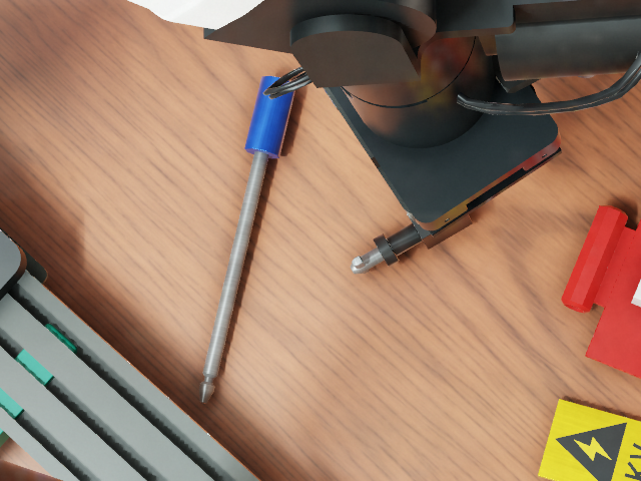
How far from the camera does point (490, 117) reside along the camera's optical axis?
766mm

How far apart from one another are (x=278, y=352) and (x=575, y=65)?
11.49 inches

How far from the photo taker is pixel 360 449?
908mm

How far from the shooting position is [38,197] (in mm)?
955

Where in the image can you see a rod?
[260, 128]

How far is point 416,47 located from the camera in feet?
2.125

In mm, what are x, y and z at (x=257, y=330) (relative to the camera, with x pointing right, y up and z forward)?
(-29, -42, 926)

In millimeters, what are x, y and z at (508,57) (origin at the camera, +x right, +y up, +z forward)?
(64, 62, 673)

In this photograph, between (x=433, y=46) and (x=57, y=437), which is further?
(x=57, y=437)

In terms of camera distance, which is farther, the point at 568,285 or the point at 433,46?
the point at 568,285

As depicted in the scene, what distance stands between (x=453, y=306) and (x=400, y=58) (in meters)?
0.303

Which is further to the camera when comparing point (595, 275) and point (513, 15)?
point (595, 275)

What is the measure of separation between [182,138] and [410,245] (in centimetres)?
12.5

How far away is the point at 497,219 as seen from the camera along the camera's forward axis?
92.3cm

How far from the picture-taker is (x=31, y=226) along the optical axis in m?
0.952

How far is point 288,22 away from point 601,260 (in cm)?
32.5

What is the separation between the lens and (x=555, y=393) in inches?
35.49

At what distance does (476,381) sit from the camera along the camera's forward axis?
90.8 centimetres
